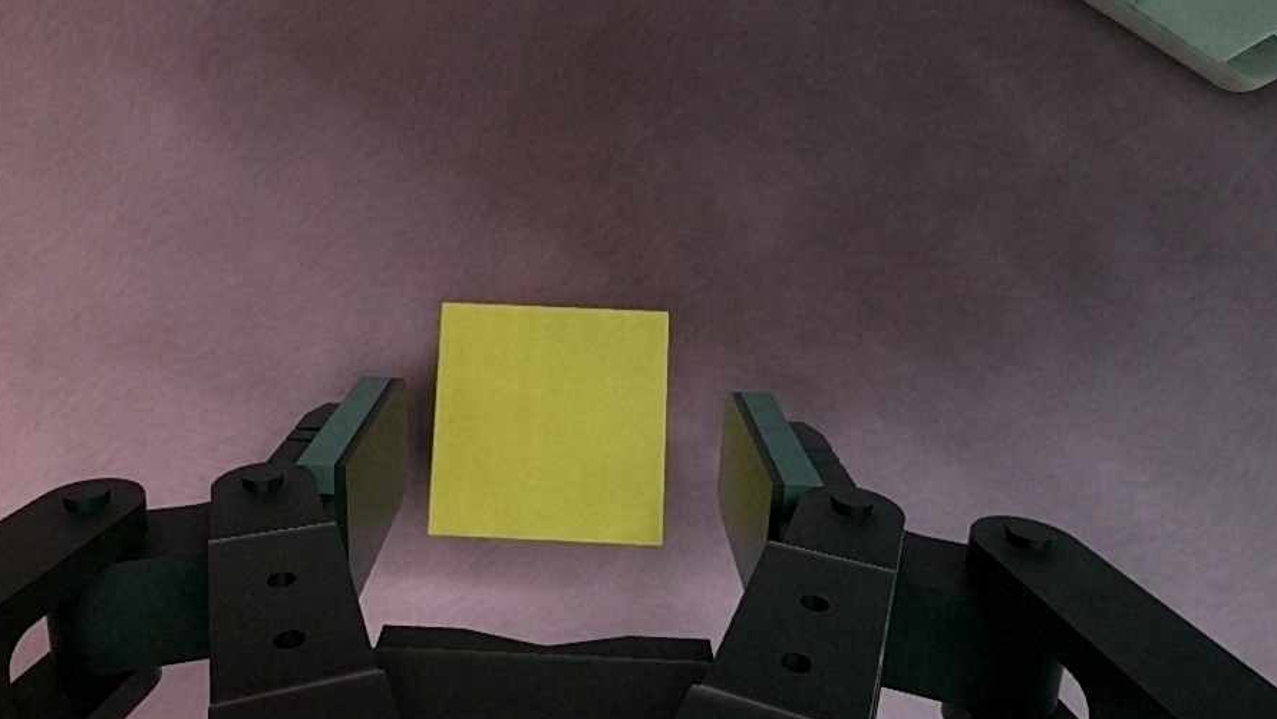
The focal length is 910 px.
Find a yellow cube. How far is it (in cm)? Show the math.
Pixel: (594, 454)
Edge pixels: (544, 539), (554, 307)
Span in the image = √((554 - 544)² + (539 - 307)²) = 232 px
True span ≈ 3.5 cm
Depth = focal length · true span / span in the image = 910 · 3.5 / 232 = 13.7 cm
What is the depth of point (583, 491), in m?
0.136
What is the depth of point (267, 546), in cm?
8.6
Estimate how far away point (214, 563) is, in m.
0.083
